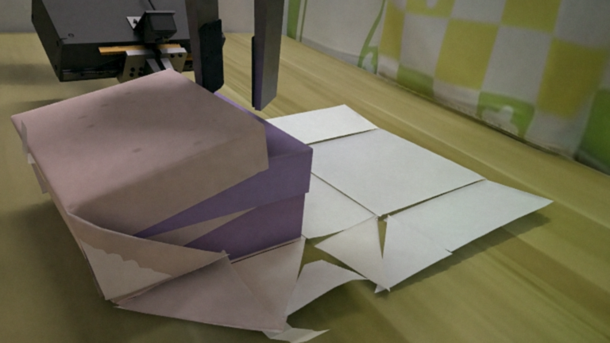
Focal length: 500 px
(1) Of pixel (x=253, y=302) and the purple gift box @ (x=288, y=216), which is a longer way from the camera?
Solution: The purple gift box @ (x=288, y=216).
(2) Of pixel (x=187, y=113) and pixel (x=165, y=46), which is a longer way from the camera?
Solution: Pixel (x=165, y=46).
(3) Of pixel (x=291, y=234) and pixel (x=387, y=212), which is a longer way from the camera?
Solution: Pixel (x=387, y=212).
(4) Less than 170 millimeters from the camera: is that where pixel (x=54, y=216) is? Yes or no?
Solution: No.
